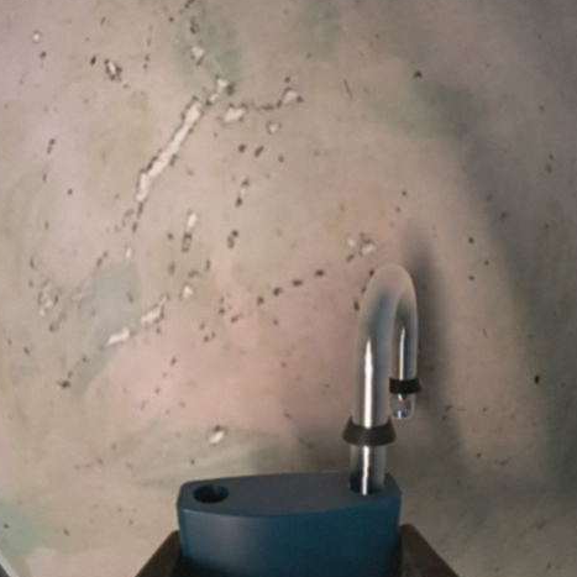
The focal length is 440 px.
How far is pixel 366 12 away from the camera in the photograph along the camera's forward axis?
0.111 metres

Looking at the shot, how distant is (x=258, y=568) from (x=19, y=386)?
0.331 feet

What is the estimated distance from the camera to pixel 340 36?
4.40 inches

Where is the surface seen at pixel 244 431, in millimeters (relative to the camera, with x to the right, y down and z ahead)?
(-13, 42, 124)

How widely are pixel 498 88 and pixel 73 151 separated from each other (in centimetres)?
12.9

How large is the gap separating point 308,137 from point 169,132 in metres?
0.039

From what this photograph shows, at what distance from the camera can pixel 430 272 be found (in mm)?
118

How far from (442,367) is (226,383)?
0.063m

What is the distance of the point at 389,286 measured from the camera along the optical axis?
83mm

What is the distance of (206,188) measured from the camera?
117 mm

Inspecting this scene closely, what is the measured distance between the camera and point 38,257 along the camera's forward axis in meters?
0.121

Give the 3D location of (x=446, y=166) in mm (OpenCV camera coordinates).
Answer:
(45, -34, 115)

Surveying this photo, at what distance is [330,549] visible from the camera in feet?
0.246

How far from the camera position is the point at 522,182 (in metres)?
0.115

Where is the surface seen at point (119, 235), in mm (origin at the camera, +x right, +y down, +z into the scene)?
(-49, -15, 119)

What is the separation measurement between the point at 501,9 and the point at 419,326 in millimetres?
105

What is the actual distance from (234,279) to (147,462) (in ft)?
0.213

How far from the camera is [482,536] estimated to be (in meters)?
0.127
